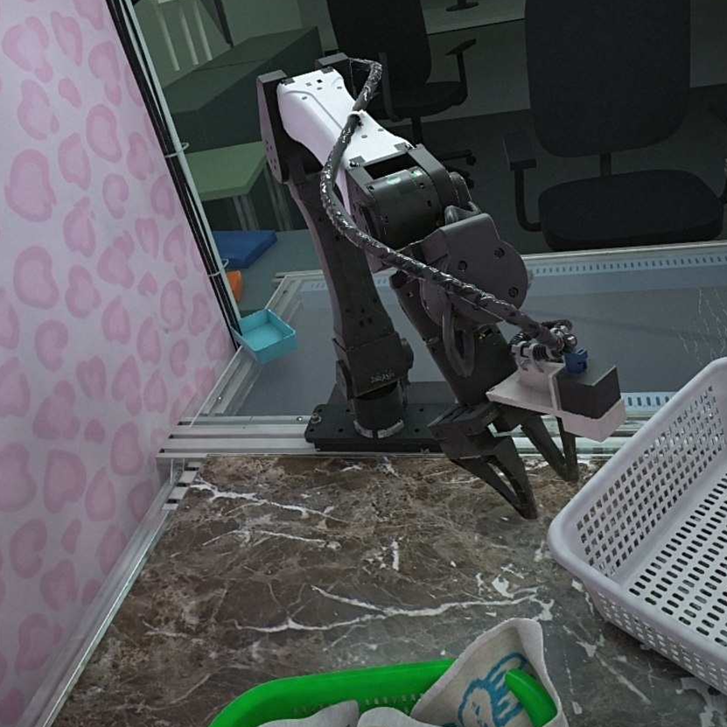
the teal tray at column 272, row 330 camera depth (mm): 1204
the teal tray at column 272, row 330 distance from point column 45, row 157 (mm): 493
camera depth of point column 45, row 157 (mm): 796
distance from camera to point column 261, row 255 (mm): 1774
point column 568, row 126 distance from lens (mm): 2129
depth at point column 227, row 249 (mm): 1769
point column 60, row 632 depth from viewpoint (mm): 798
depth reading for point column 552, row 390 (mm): 466
